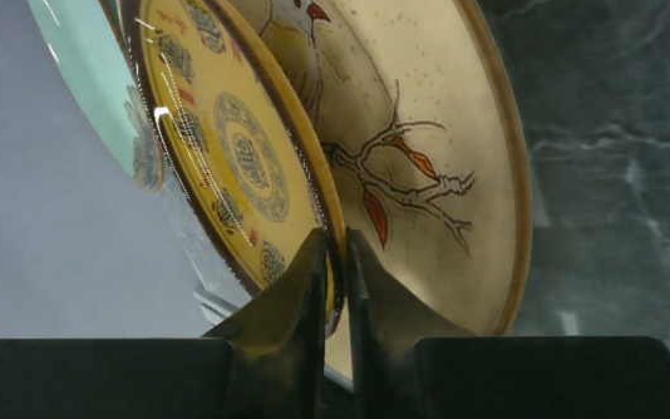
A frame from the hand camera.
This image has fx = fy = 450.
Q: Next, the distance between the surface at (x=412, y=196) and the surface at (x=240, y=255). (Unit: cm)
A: Between the surface at (x=412, y=196) and the surface at (x=240, y=255), the distance is 12.5 centimeters.
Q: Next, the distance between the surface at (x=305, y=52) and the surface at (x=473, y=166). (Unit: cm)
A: Between the surface at (x=305, y=52) and the surface at (x=473, y=166), the distance is 6.9 centimeters.
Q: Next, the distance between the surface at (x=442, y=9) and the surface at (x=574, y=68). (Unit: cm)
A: Between the surface at (x=442, y=9) and the surface at (x=574, y=68), the distance is 3.3 centimeters.
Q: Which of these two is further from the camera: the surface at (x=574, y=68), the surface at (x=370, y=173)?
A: Comparing the surface at (x=370, y=173) and the surface at (x=574, y=68), the more distant object is the surface at (x=370, y=173).
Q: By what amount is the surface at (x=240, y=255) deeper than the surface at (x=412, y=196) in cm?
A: The additional distance from the camera to the surface at (x=240, y=255), beyond the surface at (x=412, y=196), is 9.9 centimeters.
